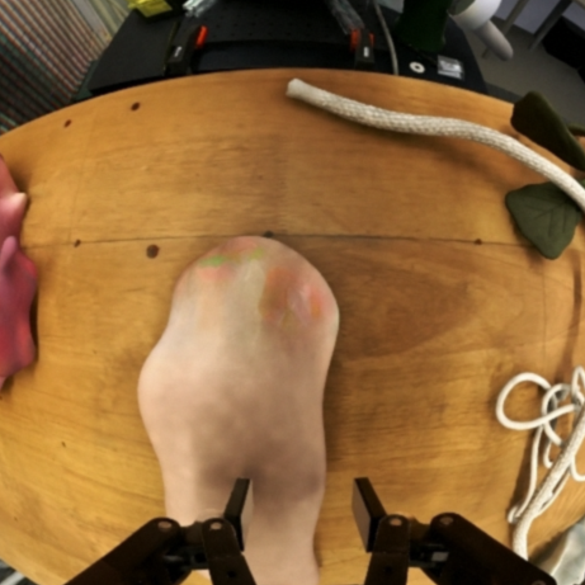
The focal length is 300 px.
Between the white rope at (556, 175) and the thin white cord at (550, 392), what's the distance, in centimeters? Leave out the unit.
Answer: 15.7
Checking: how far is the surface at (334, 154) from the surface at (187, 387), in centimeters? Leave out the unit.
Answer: 16.8
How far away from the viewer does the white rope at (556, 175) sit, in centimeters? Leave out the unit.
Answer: 13.5
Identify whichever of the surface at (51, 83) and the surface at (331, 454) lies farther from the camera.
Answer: surface at (51, 83)
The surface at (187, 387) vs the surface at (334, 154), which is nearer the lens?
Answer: surface at (187, 387)
